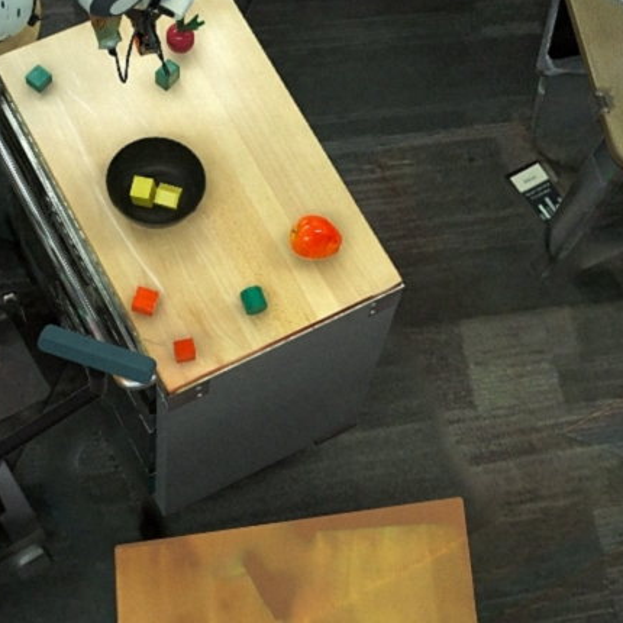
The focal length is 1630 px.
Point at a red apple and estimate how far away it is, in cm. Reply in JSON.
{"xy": [304, 232], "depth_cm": 276.8}
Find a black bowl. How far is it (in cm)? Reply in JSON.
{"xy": [171, 161], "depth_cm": 285.1}
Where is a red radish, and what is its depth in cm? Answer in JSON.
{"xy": [177, 34], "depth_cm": 291.9}
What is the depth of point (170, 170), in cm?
285.7
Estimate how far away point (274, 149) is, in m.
2.911
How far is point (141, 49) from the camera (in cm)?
279.7
